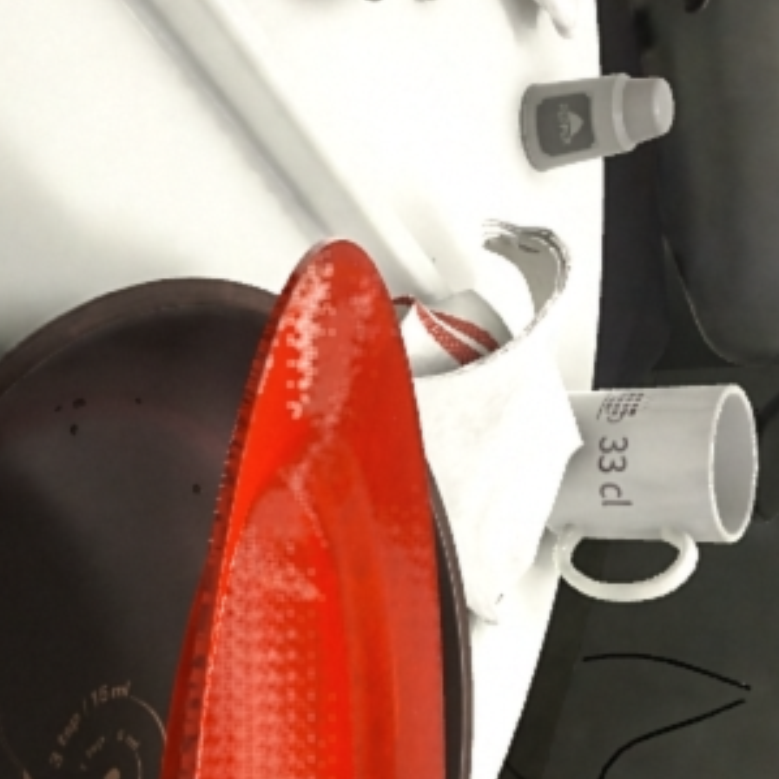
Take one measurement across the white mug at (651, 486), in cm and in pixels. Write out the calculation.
True size ≈ 11.1 cm
Edge pixels: (651, 388), (651, 598)
Size in the image = 598 - 388 = 210 px
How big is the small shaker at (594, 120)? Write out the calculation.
True size ≈ 7.6 cm
Edge pixels: (519, 130), (671, 111)
Size in the image = √((671 - 519)² + (130 - 111)²) = 153 px
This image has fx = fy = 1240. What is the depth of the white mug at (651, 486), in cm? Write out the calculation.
Depth = focal length · true size / size in the image = 1240 · 11.1 / 210 = 65.5 cm
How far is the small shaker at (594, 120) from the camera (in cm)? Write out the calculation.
Depth = focal length · true size / size in the image = 1240 · 7.6 / 153 = 61.6 cm
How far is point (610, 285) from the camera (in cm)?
130.2
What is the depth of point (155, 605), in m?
0.43
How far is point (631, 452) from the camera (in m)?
0.64
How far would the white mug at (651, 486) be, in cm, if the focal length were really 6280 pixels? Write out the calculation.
Depth = focal length · true size / size in the image = 6280 · 11.1 / 210 = 331.9 cm
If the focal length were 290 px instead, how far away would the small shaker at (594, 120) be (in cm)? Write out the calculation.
Depth = focal length · true size / size in the image = 290 · 7.6 / 153 = 14.4 cm
